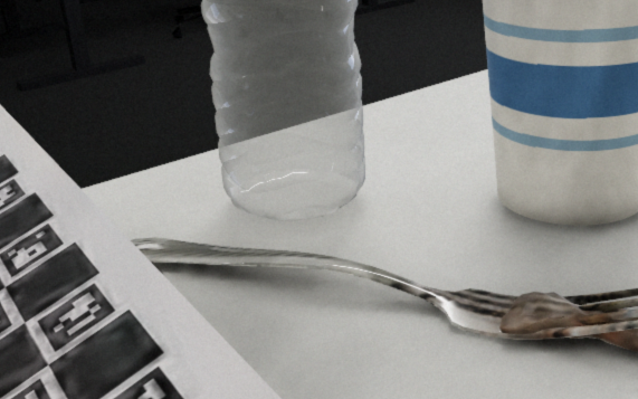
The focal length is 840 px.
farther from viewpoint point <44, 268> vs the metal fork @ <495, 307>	metal fork @ <495, 307>
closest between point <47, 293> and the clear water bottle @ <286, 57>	point <47, 293>
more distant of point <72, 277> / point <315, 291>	point <315, 291>
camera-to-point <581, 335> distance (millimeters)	270
